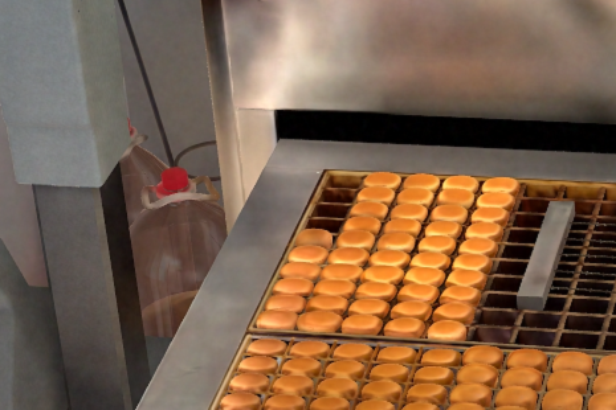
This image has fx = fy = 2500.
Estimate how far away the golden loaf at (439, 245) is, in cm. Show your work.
Actual span ≈ 5.8 cm
Endpoints: (418, 245), (455, 245)
Span in pixels = 455 - 418 = 37 px
Depth = focal length · actual span / span in pixels = 2500 · 5.8 / 37 = 391.9 cm
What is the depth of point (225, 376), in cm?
365.8
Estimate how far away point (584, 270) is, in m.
3.870
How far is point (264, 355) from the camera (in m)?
3.702
